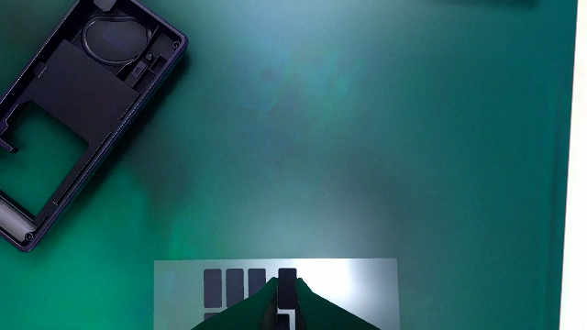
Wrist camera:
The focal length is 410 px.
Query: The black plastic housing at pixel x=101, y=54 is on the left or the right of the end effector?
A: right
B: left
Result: B: left
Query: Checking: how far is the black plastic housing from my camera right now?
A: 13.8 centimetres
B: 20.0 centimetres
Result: B: 20.0 centimetres
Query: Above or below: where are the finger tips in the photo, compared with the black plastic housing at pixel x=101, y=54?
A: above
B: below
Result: B: below
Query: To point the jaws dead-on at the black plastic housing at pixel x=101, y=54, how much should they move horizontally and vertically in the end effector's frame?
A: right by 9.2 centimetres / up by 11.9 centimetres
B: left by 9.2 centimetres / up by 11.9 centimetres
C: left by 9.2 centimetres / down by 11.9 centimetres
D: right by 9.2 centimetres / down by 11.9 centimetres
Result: B: left by 9.2 centimetres / up by 11.9 centimetres
